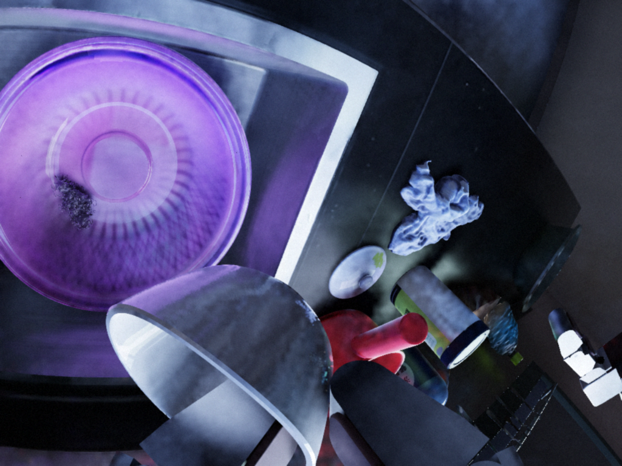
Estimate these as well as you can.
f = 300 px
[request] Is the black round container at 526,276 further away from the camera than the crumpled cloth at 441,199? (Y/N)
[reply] Y
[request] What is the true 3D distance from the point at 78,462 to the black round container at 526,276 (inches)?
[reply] Around 43.6 inches.
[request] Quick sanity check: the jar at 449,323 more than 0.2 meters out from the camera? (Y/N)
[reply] Y
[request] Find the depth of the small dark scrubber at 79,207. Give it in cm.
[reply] 33.7 centimeters.
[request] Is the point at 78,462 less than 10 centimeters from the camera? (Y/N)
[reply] N
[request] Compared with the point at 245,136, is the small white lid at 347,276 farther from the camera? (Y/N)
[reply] Y
